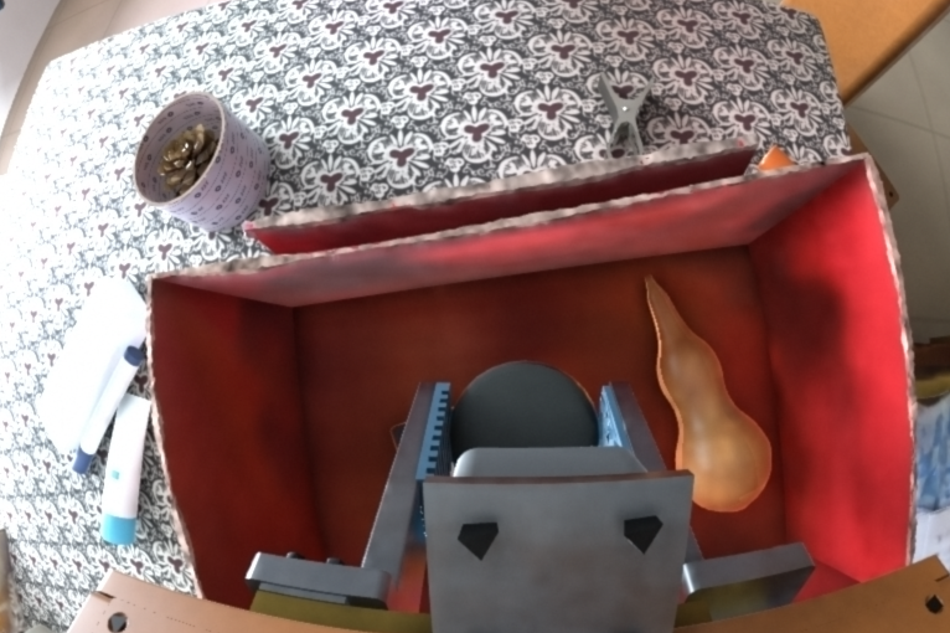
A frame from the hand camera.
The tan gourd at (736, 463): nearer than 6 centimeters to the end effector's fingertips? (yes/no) no
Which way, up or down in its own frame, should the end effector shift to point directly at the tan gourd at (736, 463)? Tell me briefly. Move down.
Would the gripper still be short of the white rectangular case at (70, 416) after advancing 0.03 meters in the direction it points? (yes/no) yes
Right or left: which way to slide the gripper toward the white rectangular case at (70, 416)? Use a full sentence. To bring the tool in line with the white rectangular case at (70, 416), nudge it left.
